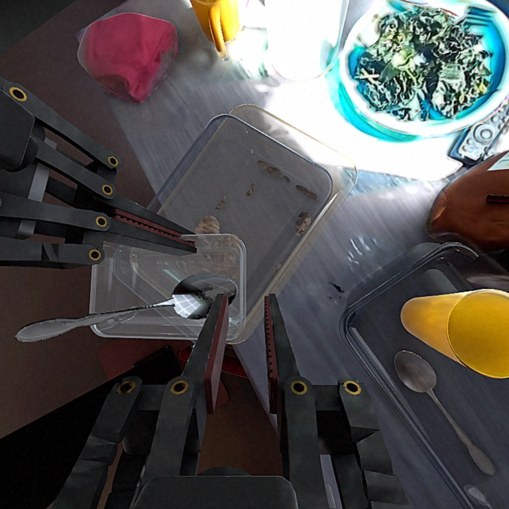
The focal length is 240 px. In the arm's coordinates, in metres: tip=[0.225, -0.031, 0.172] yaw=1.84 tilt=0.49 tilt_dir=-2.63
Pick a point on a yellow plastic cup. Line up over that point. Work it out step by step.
Yellow plastic cup: pixel (436, 319)
Spot straight below the gripper: (263, 300)
Error right in the picture ≈ 0.172 m
Error up in the picture ≈ -0.016 m
Picture right, in the arm's axes = (cos(yaw), sin(yaw)) = (cos(1.84), sin(1.84)) = (-0.266, 0.964)
Picture up, in the arm's axes = (-sin(yaw), cos(yaw)) = (-0.964, -0.266)
Move = error right · picture right + error up · picture up = 0.172 · (-0.266, 0.964) + (-0.016) · (-0.964, -0.266) = (-0.030, 0.170) m
New position = tip + move = (0.225, -0.031) + (-0.030, 0.170) = (0.195, 0.139) m
Length of the move = √((-0.030)² + 0.170²) = 0.173 m
Lined up to begin with (within 0.02 m)? 0.173 ≥ 0.02, so no
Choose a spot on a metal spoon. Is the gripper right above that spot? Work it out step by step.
Metal spoon: pixel (185, 293)
Spot straight below the gripper: (263, 300)
Error right in the picture ≈ -0.064 m
Error up in the picture ≈ 0.009 m
Picture right, in the arm's axes = (cos(yaw), sin(yaw)) = (cos(1.84), sin(1.84)) = (-0.266, 0.964)
Picture up, in the arm's axes = (-sin(yaw), cos(yaw)) = (-0.964, -0.266)
Move = error right · picture right + error up · picture up = -0.064 · (-0.266, 0.964) + 0.009 · (-0.964, -0.266) = (0.008, -0.064) m
New position = tip + move = (0.225, -0.031) + (0.008, -0.064) = (0.233, -0.095) m
Length of the move = √(0.008² + (-0.064)²) = 0.064 m
Lined up (within 0.02 m)? 0.064 ≥ 0.02, so no
